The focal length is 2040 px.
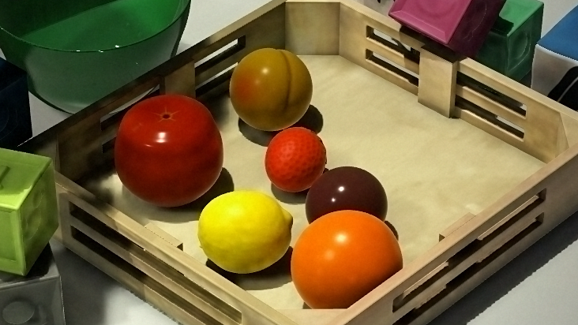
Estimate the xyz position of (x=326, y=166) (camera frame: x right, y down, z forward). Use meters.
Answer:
(0.026, 0.003, 1.438)

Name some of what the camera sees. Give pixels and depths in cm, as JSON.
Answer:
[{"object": "grey block", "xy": [31, 315], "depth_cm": 128.7}, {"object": "pink block", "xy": [456, 11], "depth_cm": 144.8}, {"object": "yellow-green block", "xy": [13, 206], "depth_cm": 124.0}, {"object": "red fruit", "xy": [149, 136], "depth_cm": 136.9}, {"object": "yellow lemon", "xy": [261, 232], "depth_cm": 131.7}, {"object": "yellow orange fruit", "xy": [272, 93], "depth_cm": 143.3}]

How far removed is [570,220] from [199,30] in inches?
13.85

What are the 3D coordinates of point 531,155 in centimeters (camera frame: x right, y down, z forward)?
(17.1, -0.5, 144.8)

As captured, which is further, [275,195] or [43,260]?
[275,195]

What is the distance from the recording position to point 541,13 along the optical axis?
4.991ft

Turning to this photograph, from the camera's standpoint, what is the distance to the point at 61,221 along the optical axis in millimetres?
1364

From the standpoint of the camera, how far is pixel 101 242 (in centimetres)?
133.9

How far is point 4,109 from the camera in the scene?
1350 mm

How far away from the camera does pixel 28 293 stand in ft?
4.186

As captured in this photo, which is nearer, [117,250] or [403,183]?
[117,250]

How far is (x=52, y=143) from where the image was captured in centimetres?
138.0

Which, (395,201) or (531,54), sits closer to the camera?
(395,201)

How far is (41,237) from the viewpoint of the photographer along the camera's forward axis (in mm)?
1291

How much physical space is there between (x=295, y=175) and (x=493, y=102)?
0.161 m

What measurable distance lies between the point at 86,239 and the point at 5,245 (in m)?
0.104

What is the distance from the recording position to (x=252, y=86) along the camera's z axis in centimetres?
143.6

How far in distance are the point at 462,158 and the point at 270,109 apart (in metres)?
0.140
